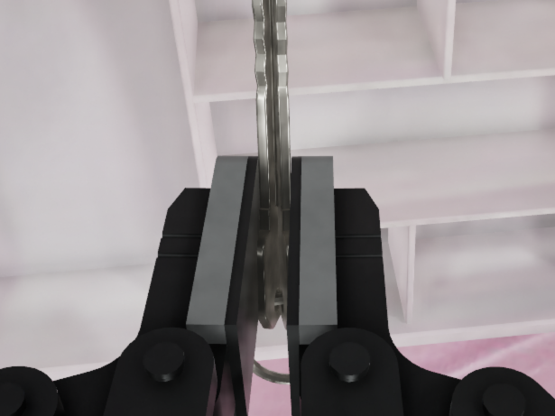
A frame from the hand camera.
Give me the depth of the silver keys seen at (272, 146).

140 millimetres.

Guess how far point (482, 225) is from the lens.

270 millimetres.

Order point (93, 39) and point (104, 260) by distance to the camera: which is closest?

Point (93, 39).

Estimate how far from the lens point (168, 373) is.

105 millimetres.

